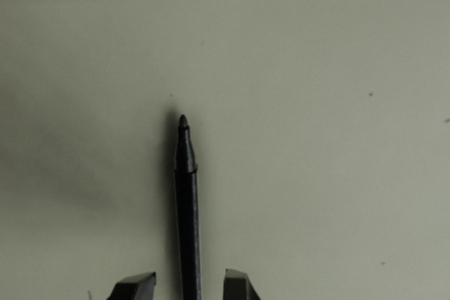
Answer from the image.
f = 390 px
Does reaching the spot at pixel x=348, y=156 mean moving the hand left or right? Answer: right
move needed by the fingertips to reach the spot at pixel x=19, y=296, gripper frame Answer: 9 cm to the left, 3 cm down and 3 cm forward
How far are the tips of the gripper jaws from the black marker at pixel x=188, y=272? Answer: 2 cm
